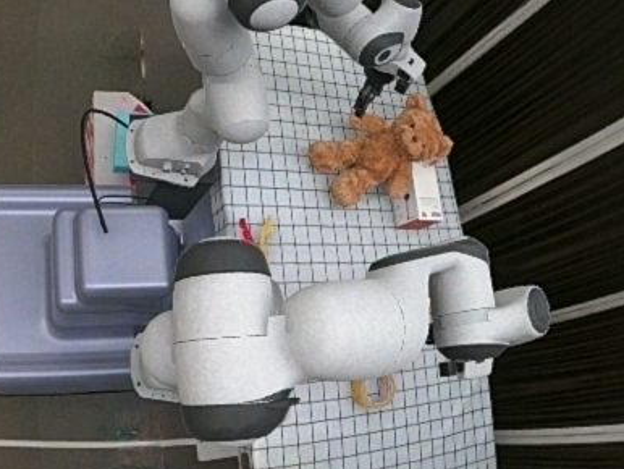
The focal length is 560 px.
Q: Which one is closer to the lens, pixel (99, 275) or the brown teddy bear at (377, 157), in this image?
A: pixel (99, 275)
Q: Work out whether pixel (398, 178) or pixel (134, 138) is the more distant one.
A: pixel (398, 178)
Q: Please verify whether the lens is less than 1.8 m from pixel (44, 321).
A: yes
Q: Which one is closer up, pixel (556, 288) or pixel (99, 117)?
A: pixel (99, 117)
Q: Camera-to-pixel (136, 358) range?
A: 1.1 m
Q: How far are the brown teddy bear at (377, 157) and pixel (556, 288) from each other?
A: 1.1 m
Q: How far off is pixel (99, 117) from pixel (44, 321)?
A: 0.7 m
